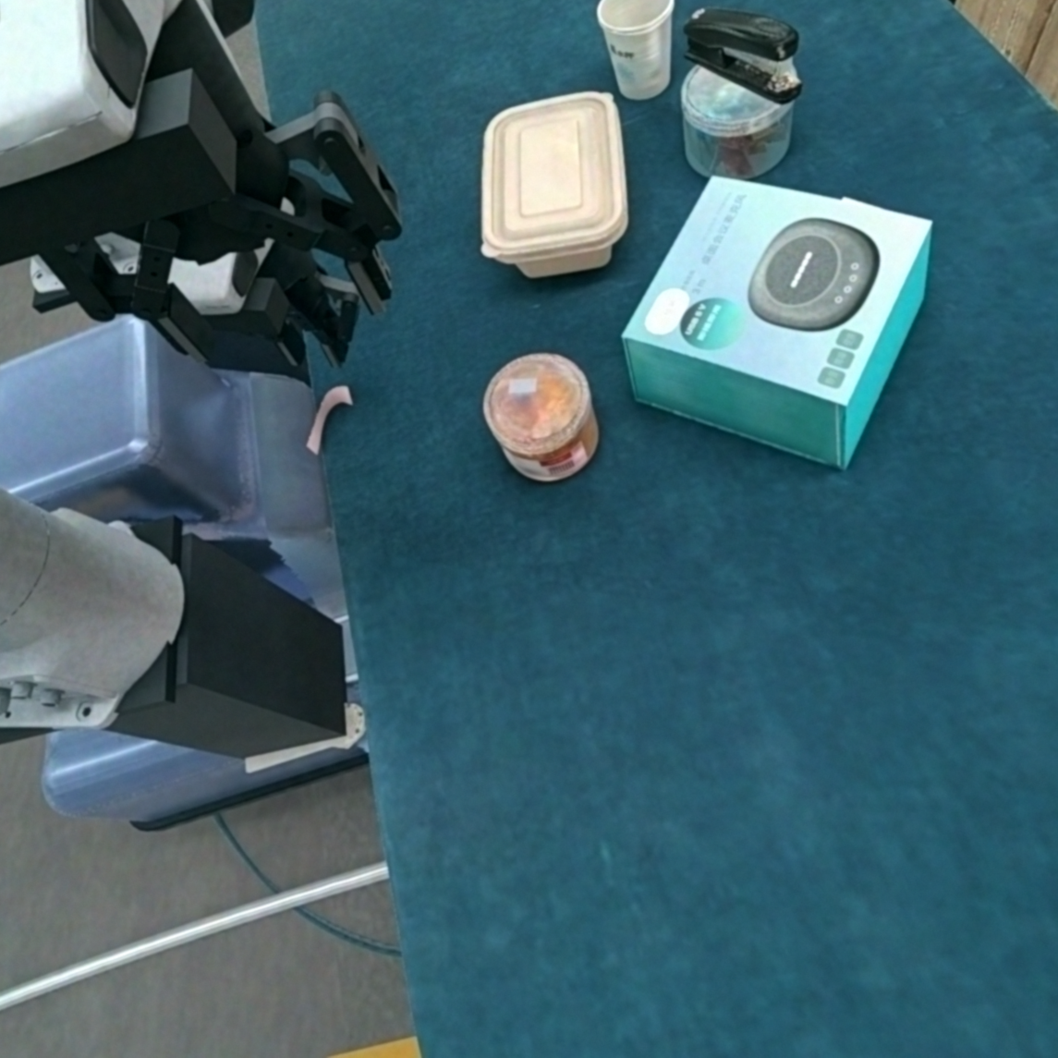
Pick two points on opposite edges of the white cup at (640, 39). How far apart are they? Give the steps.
Physical span ≈ 6.4 cm
Edges: (606, 39), (670, 39)
Span in pixels = 670 - 606 = 64 px
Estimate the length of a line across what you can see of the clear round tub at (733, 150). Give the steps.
Physical span ≈ 9.3 cm
Edges: (685, 151), (789, 139)
Span in pixels = √((789 - 685)² + (151 - 139)²) = 105 px
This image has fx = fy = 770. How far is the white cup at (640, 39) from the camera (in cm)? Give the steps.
Distance from the camera = focal length × physical span / span in pixels = 770 × 6.4 / 64 = 77.0 cm
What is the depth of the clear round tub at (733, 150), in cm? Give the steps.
Distance from the camera = focal length × physical span / span in pixels = 770 × 9.3 / 105 = 68.2 cm
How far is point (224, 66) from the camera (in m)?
0.27
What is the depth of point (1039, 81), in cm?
142.2
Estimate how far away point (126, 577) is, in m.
0.63
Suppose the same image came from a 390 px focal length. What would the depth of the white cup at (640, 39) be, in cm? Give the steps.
Distance from the camera = focal length × physical span / span in pixels = 390 × 6.4 / 64 = 39.0 cm
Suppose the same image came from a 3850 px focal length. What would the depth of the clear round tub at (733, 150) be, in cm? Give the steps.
Distance from the camera = focal length × physical span / span in pixels = 3850 × 9.3 / 105 = 341.0 cm
